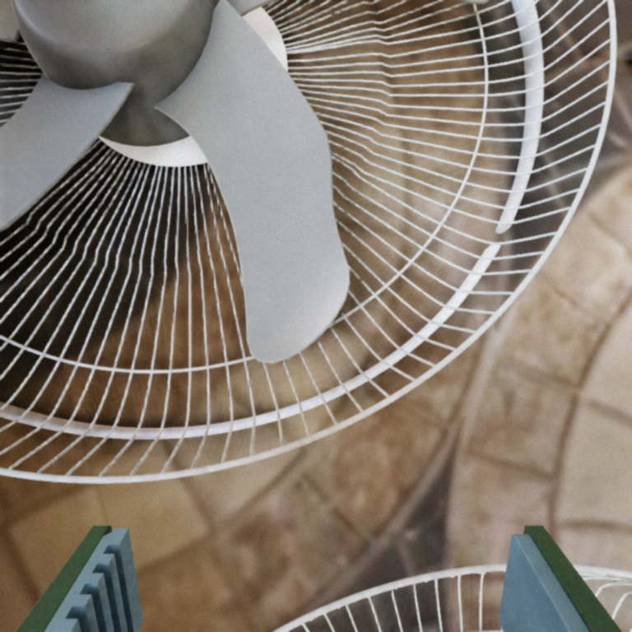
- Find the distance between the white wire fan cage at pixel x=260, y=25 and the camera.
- 24.6 cm
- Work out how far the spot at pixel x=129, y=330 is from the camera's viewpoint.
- 21.9 cm
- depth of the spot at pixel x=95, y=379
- 21.4 cm
